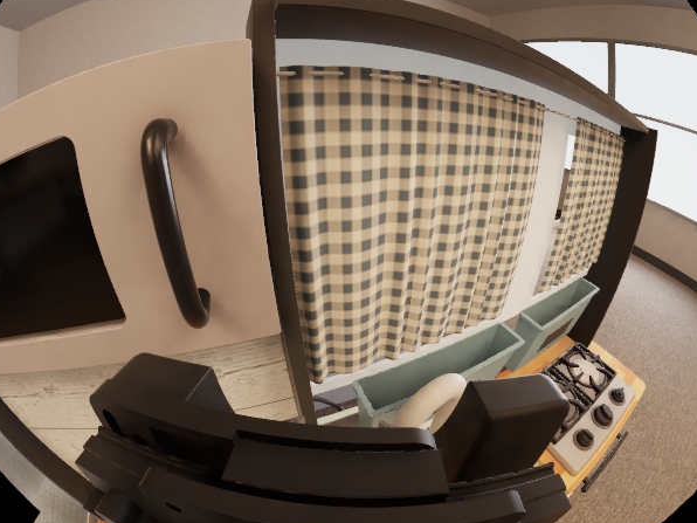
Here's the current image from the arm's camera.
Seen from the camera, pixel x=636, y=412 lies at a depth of 29.5 in.
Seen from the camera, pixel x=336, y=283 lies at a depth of 9.3 in.
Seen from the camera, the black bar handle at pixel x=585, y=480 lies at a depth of 12.2 in.
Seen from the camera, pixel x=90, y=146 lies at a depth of 3.2 in.
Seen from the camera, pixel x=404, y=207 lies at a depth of 8.9 in.
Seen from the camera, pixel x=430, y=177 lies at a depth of 8.7 in.
